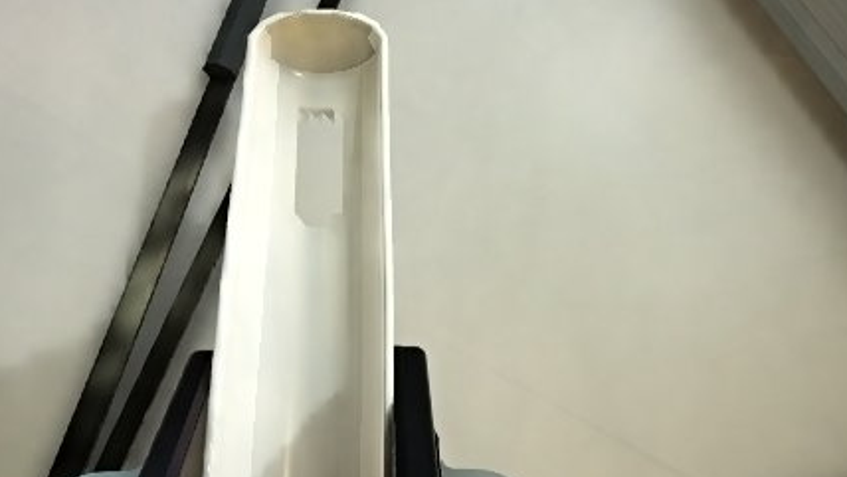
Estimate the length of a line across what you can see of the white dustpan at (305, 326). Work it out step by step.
Real size ≈ 3.0 cm
Edge pixels: (216, 326), (393, 326)
Size in pixels = 393 - 216 = 177 px
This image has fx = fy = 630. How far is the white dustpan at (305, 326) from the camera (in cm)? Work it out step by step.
Depth = focal length · real size / size in pixels = 630 · 3.0 / 177 = 10.7 cm
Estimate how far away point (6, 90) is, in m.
0.248
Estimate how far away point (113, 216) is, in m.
0.225
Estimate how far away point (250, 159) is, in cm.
12.1
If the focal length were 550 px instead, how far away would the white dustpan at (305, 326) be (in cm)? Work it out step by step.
Depth = focal length · real size / size in pixels = 550 · 3.0 / 177 = 9.3 cm
